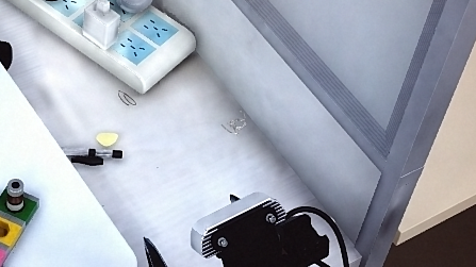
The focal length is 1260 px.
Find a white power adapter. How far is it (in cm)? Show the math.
Pixel: (97, 27)
Edges: (88, 6), (114, 42)
Size in the image = √((114 − 88)² + (42 − 6)²) = 44 px
Real size ≈ 5.3 cm
Distance from the camera = focal length × real size / size in the image = 1260 × 5.3 / 44 = 151.8 cm
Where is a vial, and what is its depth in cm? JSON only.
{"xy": [17, 204], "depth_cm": 122.8}
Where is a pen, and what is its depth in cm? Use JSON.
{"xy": [91, 157], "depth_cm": 136.9}
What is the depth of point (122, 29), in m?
1.474
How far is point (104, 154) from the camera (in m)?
1.374
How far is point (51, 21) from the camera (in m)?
1.491
